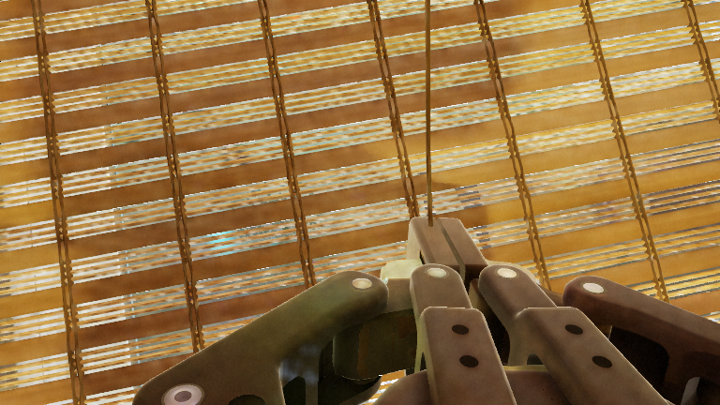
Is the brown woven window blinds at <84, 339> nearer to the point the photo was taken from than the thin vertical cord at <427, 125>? no
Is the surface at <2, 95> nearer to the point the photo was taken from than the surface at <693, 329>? no
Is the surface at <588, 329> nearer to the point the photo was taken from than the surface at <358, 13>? yes
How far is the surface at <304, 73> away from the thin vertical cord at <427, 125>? 105 mm
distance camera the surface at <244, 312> 231 mm
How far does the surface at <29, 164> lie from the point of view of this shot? 237 mm
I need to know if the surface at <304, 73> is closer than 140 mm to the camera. no
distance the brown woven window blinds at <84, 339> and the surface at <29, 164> 80 mm
